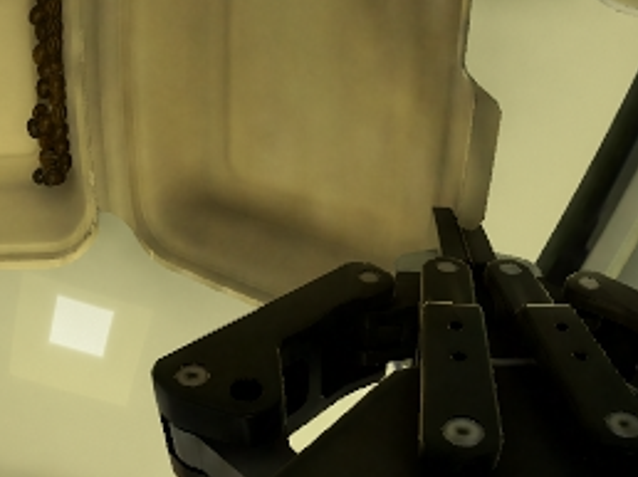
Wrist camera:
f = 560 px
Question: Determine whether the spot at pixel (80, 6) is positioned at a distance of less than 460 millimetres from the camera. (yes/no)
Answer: yes

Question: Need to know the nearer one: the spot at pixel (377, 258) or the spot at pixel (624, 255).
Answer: the spot at pixel (377, 258)

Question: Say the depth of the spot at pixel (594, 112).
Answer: 311 millimetres

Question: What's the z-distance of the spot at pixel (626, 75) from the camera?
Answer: 303 millimetres

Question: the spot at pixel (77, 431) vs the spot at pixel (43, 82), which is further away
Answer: the spot at pixel (77, 431)

